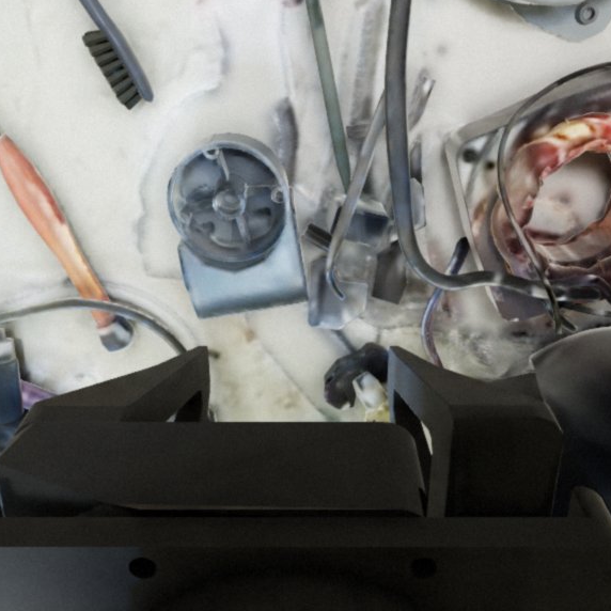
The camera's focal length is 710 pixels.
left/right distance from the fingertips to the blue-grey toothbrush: 59 mm to the left
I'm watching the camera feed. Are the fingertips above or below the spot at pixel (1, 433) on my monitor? above
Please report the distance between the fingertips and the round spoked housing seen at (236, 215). 67 mm
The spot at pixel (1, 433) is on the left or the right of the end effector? left
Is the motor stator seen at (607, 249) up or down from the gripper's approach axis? up
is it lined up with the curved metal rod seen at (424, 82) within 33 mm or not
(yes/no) no
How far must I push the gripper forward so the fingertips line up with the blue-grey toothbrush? 67 mm
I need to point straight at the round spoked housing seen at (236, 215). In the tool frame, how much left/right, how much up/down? 22 mm to the left, 26 mm up
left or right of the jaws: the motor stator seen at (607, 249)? right
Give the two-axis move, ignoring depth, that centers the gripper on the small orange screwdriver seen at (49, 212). 91 mm to the left, 24 mm up
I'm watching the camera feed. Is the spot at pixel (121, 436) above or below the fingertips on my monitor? below
